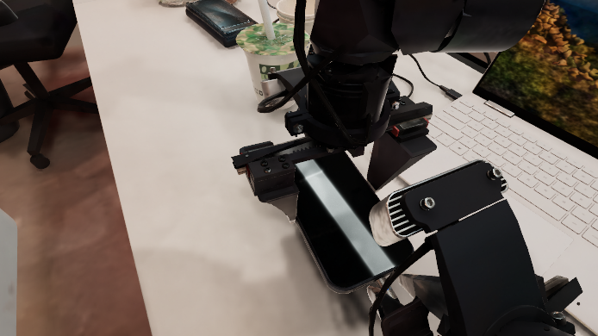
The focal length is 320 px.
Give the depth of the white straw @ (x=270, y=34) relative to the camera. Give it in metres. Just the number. 0.402
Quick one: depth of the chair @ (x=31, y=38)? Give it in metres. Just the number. 1.117
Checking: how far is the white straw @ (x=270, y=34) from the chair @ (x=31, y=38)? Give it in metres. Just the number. 1.191
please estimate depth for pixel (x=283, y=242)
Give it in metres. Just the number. 0.317
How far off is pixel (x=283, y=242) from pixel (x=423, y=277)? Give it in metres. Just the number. 0.134
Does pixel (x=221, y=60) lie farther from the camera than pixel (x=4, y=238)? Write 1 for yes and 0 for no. 1
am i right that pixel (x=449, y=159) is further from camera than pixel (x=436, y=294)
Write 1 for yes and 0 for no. 1
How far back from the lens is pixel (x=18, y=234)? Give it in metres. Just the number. 1.156
